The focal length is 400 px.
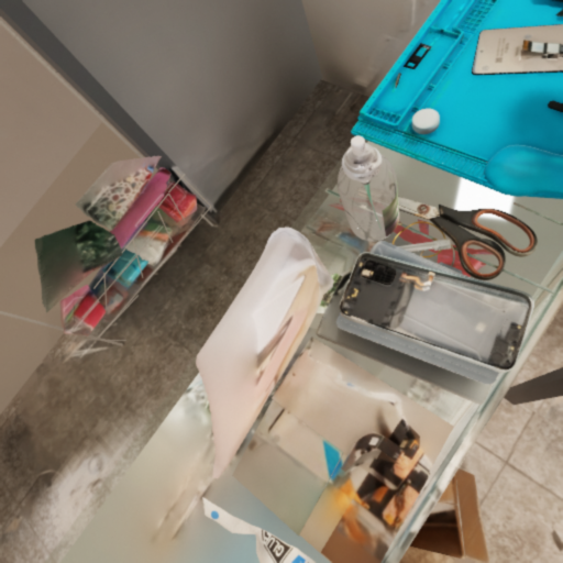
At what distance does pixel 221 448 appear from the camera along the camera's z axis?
448mm

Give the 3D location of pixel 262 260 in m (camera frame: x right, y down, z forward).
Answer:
(-0.020, -0.022, 0.416)

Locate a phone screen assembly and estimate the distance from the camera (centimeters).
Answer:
(507, 43), 51.4 centimeters

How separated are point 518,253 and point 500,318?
0.10m

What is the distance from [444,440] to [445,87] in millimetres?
434

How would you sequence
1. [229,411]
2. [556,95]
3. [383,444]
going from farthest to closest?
[556,95] → [229,411] → [383,444]

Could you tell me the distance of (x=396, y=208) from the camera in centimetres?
43.7

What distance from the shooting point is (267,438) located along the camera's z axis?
1.482 ft

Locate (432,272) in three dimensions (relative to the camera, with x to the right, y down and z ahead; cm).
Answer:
(15.1, -0.9, 39.8)

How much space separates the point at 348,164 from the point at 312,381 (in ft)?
0.78

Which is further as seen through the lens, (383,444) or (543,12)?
(543,12)

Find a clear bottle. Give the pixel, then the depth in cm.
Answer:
(370,197), 39.0 cm

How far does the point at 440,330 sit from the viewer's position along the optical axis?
0.38 metres

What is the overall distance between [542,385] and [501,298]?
0.84 meters

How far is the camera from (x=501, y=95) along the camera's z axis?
0.49 meters

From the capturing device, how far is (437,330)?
0.38 meters

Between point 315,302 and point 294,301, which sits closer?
point 294,301

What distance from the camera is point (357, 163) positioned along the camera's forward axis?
363 mm

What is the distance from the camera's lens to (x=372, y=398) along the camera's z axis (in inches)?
16.94
